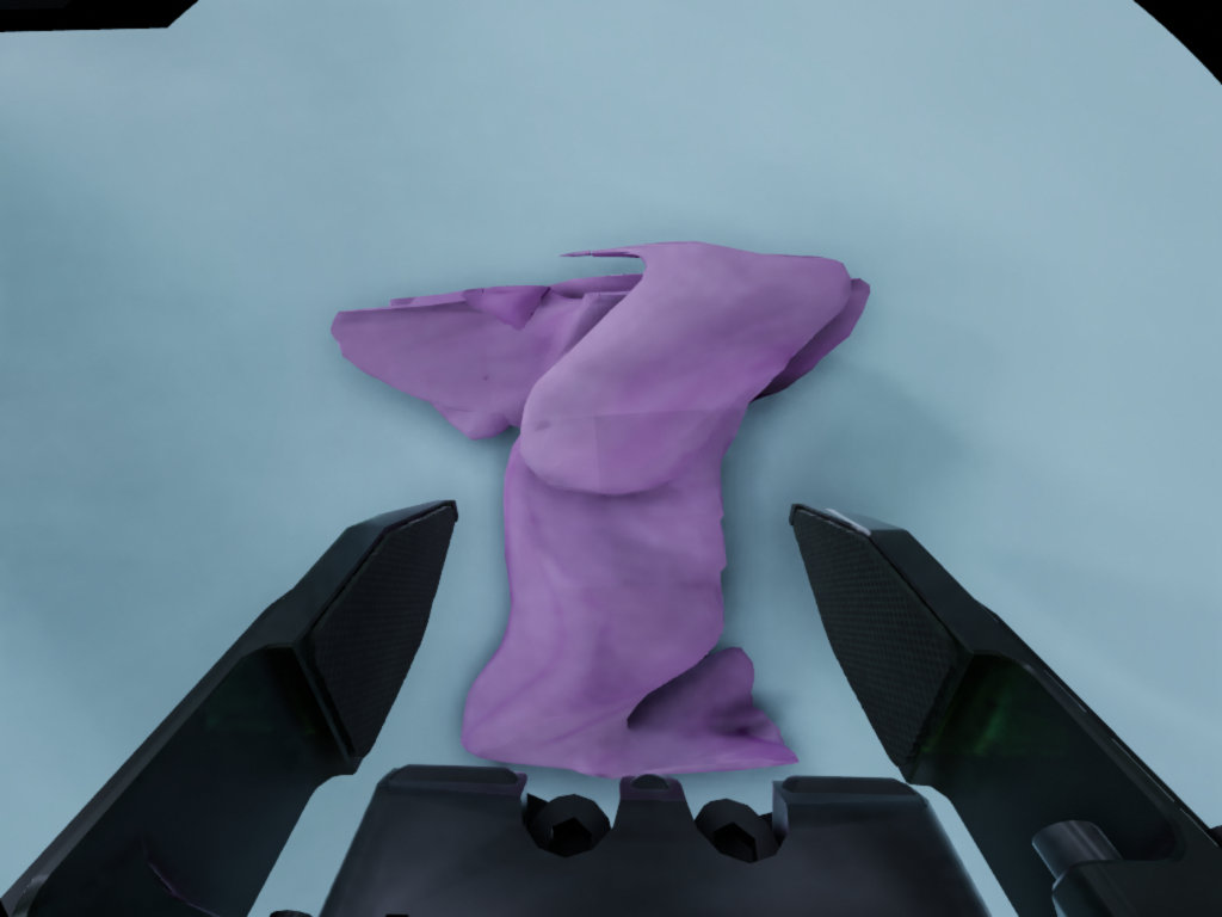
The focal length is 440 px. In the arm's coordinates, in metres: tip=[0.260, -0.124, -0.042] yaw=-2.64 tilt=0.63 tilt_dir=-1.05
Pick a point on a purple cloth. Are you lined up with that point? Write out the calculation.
Purple cloth: at (611, 517)
Spot straight below the gripper: (624, 515)
Error right in the image ≈ -0.004 m
Error up in the image ≈ 0.000 m
Image right, in the arm's axes = (cos(yaw), sin(yaw)) = (cos(-2.64), sin(-2.64)) = (-0.877, -0.481)
Image up, in the arm's axes = (-sin(yaw), cos(yaw)) = (0.481, -0.877)
Move = error right * image right + error up * image up = -0.004 * (-0.877, -0.481) + 0.000 * (0.481, -0.877) = (0.004, 0.002) m
New position = tip + move = (0.260, -0.124) + (0.004, 0.002) = (0.264, -0.122) m
Distance to move = sqrt(0.004^2 + 0.002^2) = 0.004 m
Lined up (within 0.02 m)? 0.004 < 0.02, so yes
